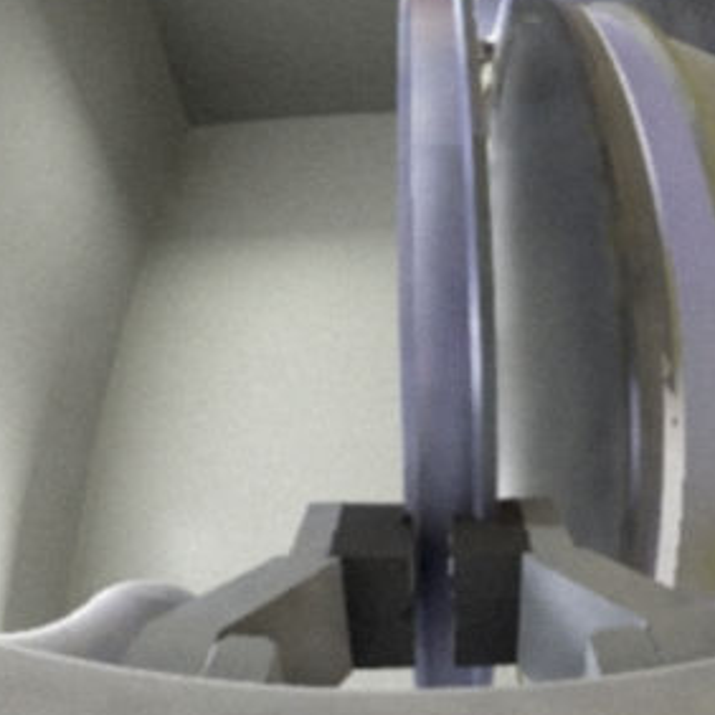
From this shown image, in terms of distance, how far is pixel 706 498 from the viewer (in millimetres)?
95

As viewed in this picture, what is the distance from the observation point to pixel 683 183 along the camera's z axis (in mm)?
101

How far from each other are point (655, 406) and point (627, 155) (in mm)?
44

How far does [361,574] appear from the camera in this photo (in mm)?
72

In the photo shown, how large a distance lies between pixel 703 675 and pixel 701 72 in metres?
0.14

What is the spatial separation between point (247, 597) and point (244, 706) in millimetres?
26

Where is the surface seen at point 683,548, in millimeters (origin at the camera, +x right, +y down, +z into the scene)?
(55, 34, 96)

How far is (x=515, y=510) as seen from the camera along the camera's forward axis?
79mm

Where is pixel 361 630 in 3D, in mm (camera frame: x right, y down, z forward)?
(0, 34, 74)

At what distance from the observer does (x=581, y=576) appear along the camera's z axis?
61 mm

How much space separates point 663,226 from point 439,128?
0.04m

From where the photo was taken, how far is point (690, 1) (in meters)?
0.28

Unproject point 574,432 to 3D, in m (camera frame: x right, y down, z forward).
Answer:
(0.050, 0.018, 0.141)

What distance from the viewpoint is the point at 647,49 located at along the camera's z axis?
0.400ft

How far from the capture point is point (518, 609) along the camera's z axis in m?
0.07

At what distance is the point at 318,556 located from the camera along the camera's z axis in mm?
71
